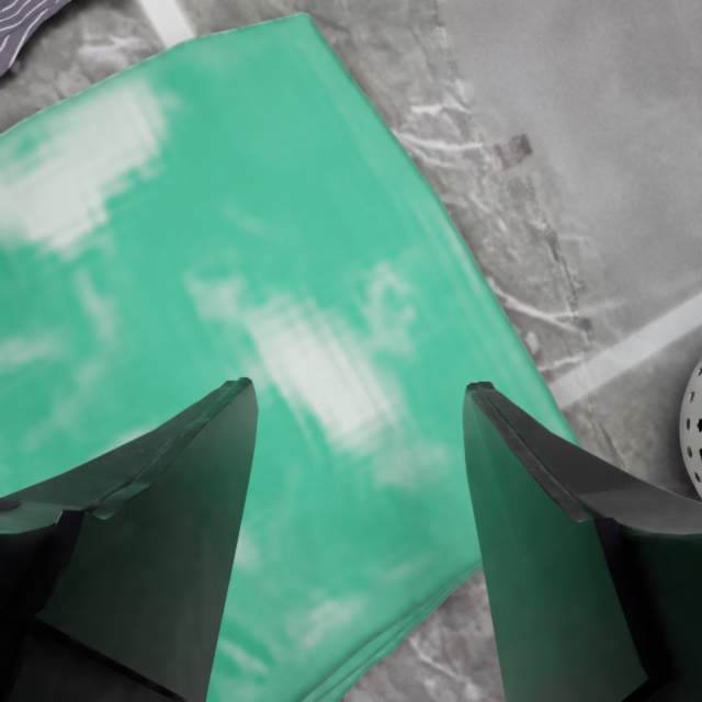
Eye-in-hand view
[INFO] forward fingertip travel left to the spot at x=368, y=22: 18 cm.
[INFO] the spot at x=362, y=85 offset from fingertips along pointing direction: 16 cm.
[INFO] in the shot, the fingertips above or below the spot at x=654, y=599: Above.
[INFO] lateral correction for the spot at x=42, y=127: Left.
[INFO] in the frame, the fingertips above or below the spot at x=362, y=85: Below.
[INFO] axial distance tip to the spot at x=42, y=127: 12 cm.
